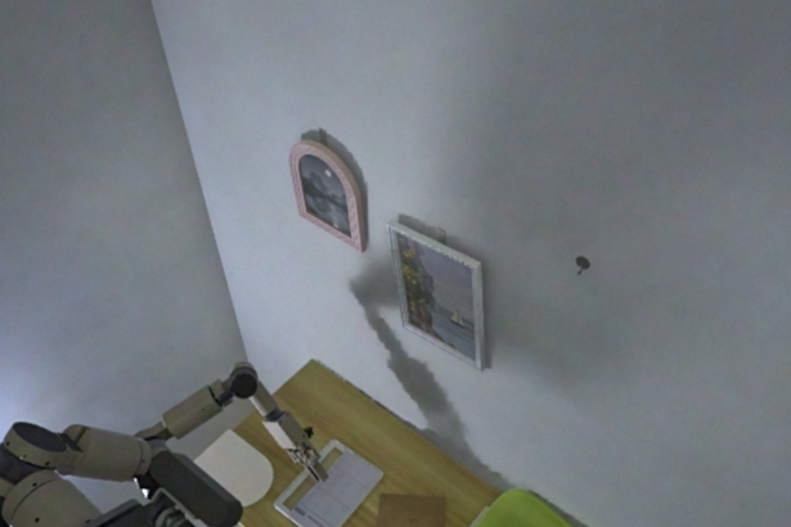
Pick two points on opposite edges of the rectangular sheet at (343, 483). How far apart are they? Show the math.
Actual size ≈ 20.7 cm
Edge pixels: (308, 526), (363, 460)
Size in the image = √((363 - 308)² + (526 - 460)²) = 86 px
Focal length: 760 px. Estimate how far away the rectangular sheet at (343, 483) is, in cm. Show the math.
Distance = focal length × actual size / size in the image = 760 × 20.7 / 86 = 182.9 cm
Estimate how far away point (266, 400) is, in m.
1.746
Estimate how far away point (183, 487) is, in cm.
109.0
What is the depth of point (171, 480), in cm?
110.1
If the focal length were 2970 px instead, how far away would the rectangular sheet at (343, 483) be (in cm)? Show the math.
Distance = focal length × actual size / size in the image = 2970 × 20.7 / 86 = 714.9 cm
